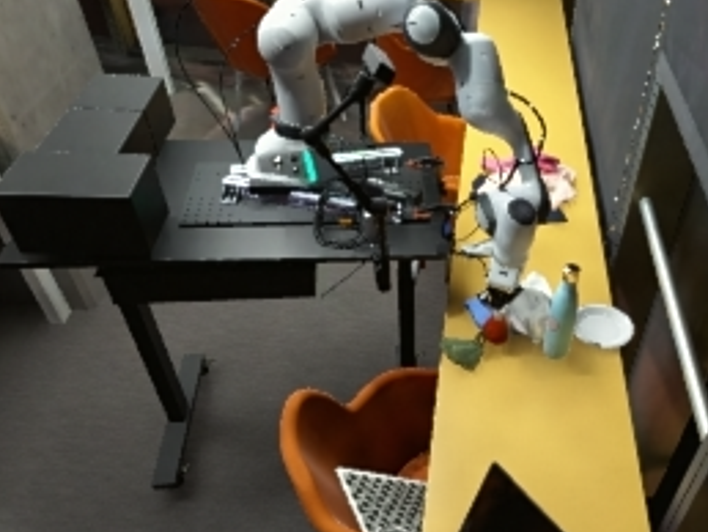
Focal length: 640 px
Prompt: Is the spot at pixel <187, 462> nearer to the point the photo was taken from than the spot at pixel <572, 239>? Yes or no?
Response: no

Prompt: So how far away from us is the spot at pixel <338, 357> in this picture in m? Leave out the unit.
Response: 2.66

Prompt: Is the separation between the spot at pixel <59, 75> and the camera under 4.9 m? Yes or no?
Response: yes

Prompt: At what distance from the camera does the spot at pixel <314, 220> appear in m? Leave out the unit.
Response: 1.70

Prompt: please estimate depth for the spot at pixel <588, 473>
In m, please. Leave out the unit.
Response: 1.24

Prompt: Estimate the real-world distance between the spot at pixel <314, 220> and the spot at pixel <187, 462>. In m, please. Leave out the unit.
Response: 1.09

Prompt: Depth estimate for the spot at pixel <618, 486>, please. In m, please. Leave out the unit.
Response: 1.20

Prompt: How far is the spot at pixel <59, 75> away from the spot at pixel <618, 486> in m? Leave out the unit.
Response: 2.54

